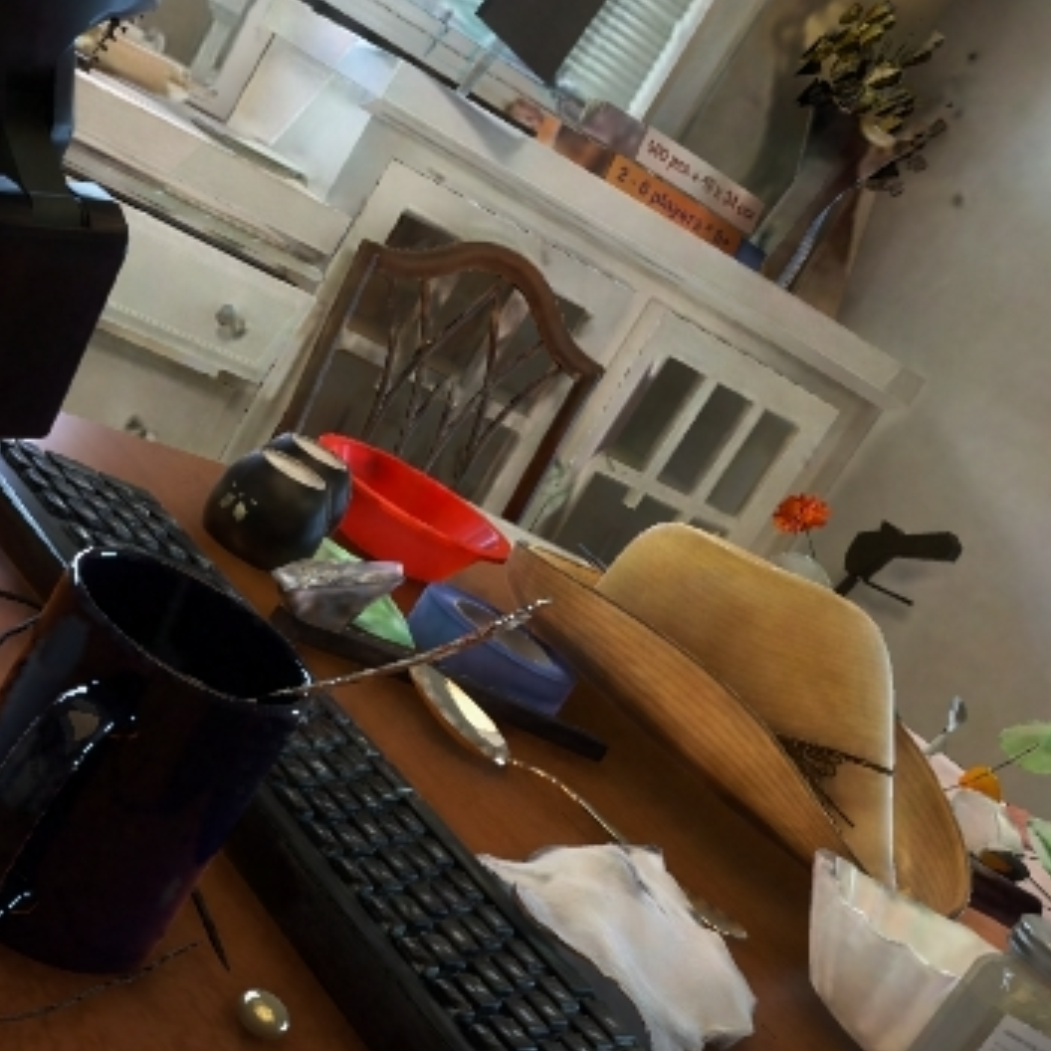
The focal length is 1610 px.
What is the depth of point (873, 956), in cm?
70.7
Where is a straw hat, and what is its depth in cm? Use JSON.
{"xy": [777, 730], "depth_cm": 88.7}
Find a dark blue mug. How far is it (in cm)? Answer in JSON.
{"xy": [52, 873], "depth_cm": 44.9}
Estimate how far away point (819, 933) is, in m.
0.749
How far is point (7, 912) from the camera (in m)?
0.440
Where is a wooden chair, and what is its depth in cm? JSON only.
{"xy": [538, 467], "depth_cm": 228.0}
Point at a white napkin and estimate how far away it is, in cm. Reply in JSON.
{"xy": [571, 903], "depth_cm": 64.1}
